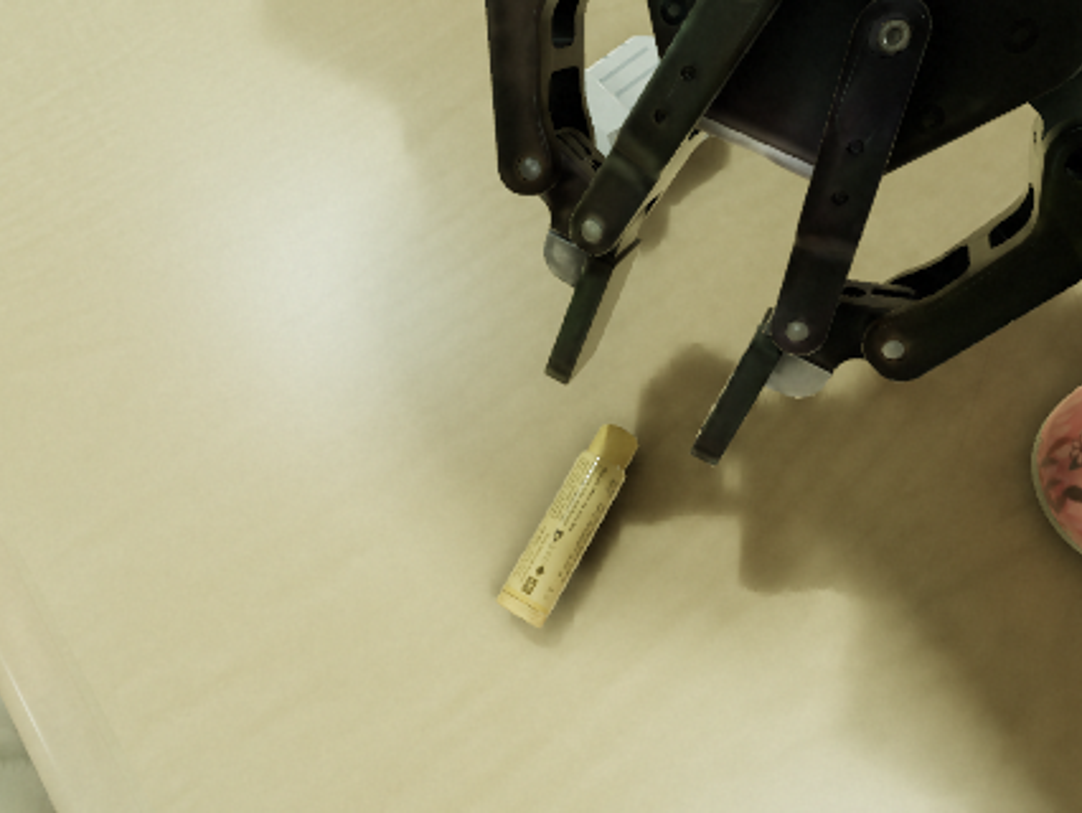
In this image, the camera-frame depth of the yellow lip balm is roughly 9 inches.
